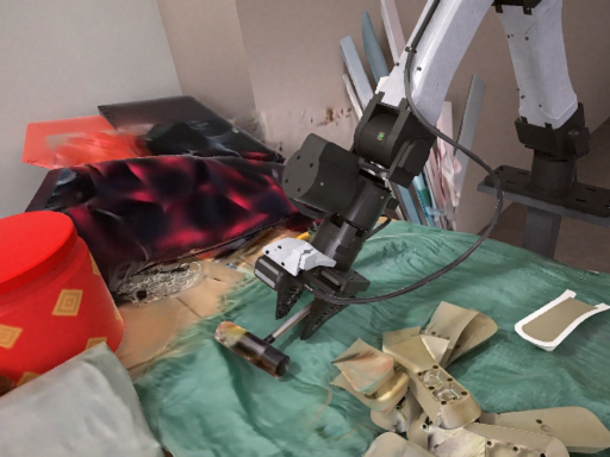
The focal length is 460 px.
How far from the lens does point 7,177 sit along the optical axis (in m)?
0.94

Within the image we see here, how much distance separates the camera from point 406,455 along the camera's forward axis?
0.40m

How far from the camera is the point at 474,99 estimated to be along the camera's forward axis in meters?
1.33

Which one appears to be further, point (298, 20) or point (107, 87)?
point (107, 87)

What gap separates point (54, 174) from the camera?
70.6cm

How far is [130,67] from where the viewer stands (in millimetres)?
1034

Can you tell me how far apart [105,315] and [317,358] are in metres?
0.28

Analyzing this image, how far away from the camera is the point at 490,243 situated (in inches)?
26.66

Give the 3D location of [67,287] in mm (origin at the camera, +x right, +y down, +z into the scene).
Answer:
(-272, 68, 529)

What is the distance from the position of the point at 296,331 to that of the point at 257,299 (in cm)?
8.6

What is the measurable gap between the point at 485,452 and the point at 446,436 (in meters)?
0.04

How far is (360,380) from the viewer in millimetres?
458

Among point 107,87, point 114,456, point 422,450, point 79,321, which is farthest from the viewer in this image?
point 107,87

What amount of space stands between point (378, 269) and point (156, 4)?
2.623 ft

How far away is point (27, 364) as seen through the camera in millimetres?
529

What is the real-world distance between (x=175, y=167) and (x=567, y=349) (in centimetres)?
59.7

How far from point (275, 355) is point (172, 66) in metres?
0.83

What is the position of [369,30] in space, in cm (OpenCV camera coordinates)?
(15.1, -46.0, 107.1)

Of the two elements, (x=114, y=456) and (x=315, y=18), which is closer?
(x=114, y=456)

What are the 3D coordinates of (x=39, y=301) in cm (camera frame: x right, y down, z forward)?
(-29.0, 8.0, 50.6)

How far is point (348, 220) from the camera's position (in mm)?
531

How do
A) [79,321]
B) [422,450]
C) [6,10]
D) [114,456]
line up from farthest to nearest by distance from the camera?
[6,10] > [79,321] > [114,456] > [422,450]

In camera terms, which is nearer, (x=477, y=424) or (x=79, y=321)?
(x=477, y=424)
